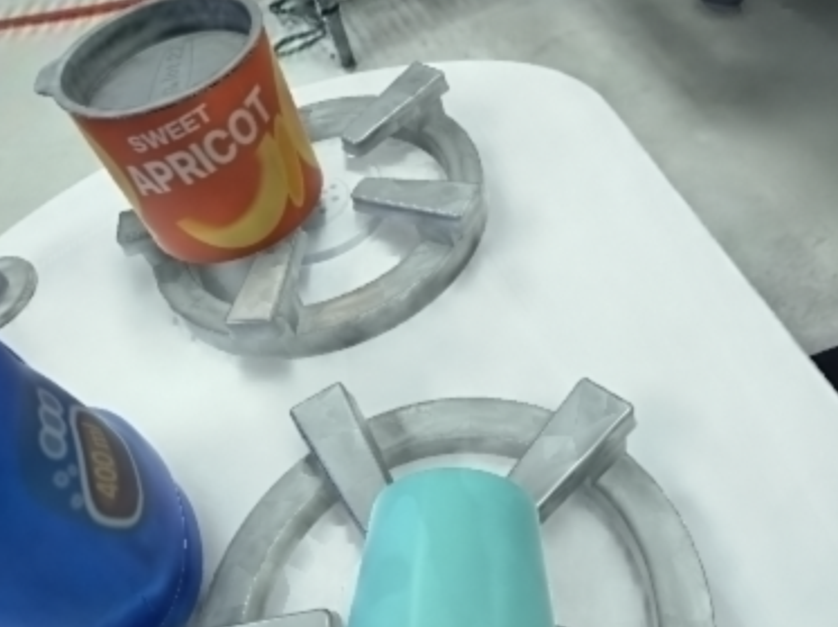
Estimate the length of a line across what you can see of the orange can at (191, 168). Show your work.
Real size ~ 6.0 cm
Endpoints: (126, 197), (301, 121)
Size in the image = sqrt((301 - 126)**2 + (197 - 121)**2) = 191 px
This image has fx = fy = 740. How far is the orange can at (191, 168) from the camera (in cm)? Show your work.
Depth = focal length * real size / size in the image = 740 * 6.0 / 191 = 23.2 cm
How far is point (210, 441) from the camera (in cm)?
24.1
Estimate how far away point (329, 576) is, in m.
0.20
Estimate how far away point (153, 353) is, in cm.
26.8
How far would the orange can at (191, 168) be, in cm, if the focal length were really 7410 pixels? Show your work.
Depth = focal length * real size / size in the image = 7410 * 6.0 / 191 = 232.8 cm
